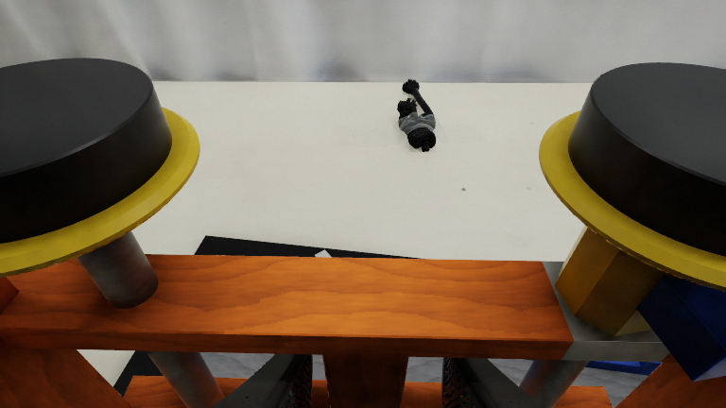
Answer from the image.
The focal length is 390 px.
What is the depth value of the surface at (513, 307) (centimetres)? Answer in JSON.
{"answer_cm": 8.1}

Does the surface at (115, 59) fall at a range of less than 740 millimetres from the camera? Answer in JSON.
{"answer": true}

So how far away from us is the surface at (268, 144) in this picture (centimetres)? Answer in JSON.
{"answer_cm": 36.0}

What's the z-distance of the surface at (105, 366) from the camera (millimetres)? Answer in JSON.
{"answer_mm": 205}

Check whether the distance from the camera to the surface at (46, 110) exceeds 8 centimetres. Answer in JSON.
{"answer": false}

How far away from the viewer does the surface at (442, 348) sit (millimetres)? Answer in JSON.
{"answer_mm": 79}

